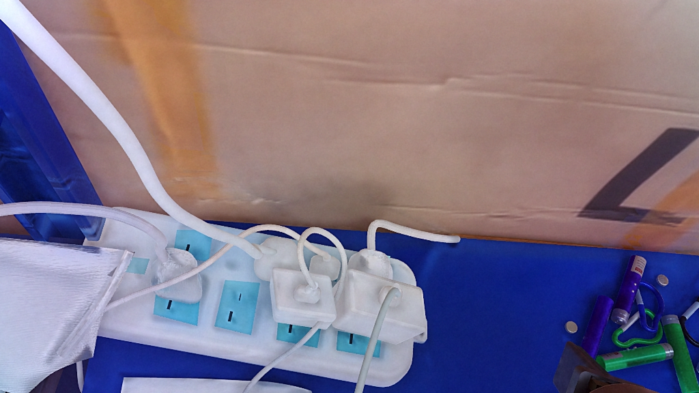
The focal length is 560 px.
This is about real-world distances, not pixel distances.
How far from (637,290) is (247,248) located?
1.125ft

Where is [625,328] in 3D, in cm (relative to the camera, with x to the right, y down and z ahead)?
(22.2, 10.6, 45.1)

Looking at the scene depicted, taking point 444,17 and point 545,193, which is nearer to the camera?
point 444,17

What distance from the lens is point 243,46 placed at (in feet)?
0.922

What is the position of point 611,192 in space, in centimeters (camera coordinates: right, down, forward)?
(19.8, -0.3, 42.2)

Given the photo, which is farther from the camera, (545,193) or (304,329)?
(545,193)

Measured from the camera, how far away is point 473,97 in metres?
0.323

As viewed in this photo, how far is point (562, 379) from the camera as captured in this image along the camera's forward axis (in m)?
0.267

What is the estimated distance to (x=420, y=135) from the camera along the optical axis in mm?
358

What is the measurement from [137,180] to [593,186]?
0.336 metres

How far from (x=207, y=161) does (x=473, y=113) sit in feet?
0.591

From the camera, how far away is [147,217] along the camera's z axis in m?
0.419

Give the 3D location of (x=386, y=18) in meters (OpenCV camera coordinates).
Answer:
(0.017, -0.083, 0.263)

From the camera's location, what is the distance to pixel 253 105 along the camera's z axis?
1.076 feet

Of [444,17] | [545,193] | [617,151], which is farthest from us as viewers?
[545,193]

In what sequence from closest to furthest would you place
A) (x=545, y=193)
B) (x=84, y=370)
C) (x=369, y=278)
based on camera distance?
(x=369, y=278), (x=545, y=193), (x=84, y=370)

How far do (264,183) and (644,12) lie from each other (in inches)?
10.30

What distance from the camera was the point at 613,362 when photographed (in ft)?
1.396

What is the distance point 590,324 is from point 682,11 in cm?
26.5

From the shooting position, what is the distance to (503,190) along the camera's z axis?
16.64 inches

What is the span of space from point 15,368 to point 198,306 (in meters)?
0.118

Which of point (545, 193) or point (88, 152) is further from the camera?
point (545, 193)

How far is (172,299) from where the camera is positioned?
389 mm
